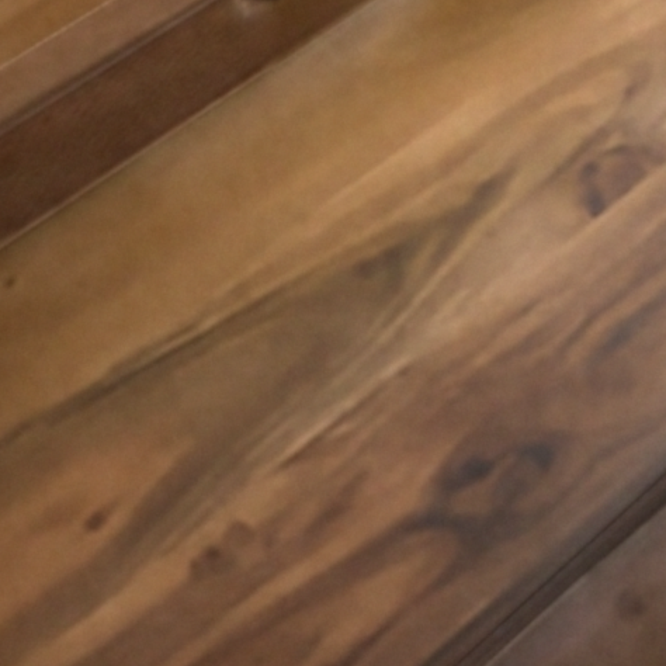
What is the distance between the camera and pixel column 79, row 446? Answer: It's 31.0 cm away.
How far is pixel column 576, row 656 from me, looking through this camera? Answer: About 31.8 cm.
Estimate how far from the lens pixel column 180, row 586 is. Answer: Pixel column 180, row 586 sits about 29.1 cm away.
